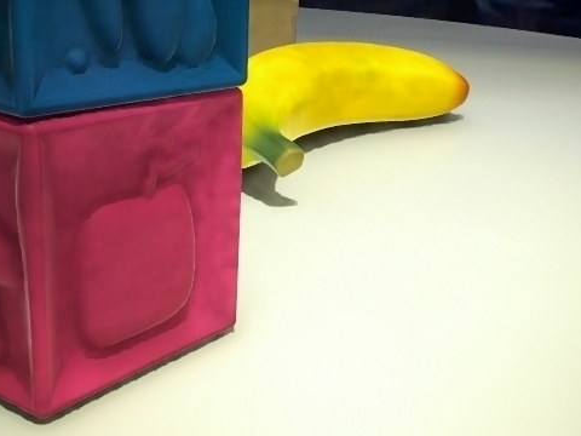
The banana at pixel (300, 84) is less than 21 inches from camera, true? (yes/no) Yes.
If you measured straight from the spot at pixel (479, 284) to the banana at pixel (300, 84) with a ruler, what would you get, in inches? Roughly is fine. 5
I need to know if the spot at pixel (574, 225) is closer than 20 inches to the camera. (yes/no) Yes.
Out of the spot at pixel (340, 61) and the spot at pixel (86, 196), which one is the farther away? spot at pixel (340, 61)
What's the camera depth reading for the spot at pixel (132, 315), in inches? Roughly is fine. 7
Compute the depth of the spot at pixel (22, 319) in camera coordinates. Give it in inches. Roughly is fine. 6
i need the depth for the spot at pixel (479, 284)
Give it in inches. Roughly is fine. 9
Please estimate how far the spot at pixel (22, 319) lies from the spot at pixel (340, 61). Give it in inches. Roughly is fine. 9
